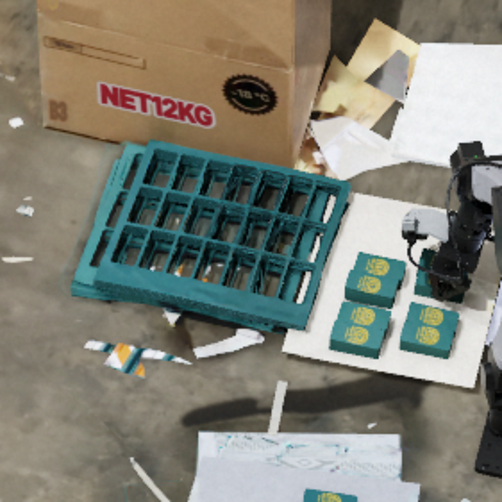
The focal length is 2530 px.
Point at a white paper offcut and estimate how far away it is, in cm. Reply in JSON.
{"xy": [349, 152], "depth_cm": 421.4}
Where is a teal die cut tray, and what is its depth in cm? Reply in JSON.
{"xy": [222, 302], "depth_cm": 391.3}
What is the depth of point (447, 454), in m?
3.835
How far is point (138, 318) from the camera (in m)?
3.933
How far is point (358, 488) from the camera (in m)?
3.767
